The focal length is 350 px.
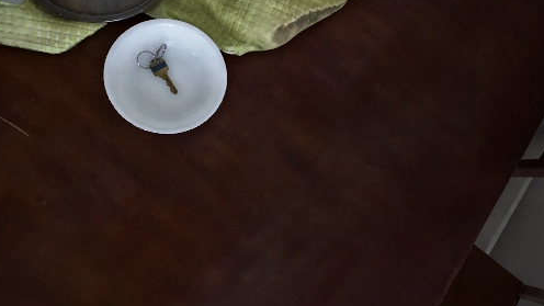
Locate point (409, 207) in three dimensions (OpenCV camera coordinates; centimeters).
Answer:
(19.1, 7.6, 49.5)

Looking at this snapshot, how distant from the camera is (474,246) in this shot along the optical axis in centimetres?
86.0

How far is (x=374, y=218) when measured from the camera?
48.1 cm

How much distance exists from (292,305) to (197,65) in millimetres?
323

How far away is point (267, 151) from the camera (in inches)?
17.91

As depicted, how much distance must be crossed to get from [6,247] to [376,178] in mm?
450

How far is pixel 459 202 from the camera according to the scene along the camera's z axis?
514 mm

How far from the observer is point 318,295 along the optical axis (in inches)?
17.85

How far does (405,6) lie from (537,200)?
105.1 cm

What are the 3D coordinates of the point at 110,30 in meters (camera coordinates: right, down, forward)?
(-0.199, -0.151, 0.423)

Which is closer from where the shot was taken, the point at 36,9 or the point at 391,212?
the point at 36,9

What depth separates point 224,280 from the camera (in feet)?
1.404

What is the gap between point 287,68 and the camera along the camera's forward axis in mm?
472

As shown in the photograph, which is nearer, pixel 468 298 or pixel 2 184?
pixel 2 184

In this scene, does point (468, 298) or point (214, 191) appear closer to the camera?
point (214, 191)

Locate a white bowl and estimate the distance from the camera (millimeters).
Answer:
(136,105), 413 millimeters

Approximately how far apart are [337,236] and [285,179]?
0.102 metres

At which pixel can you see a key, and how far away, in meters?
[159,67], 0.426 meters

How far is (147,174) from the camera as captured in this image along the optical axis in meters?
0.418
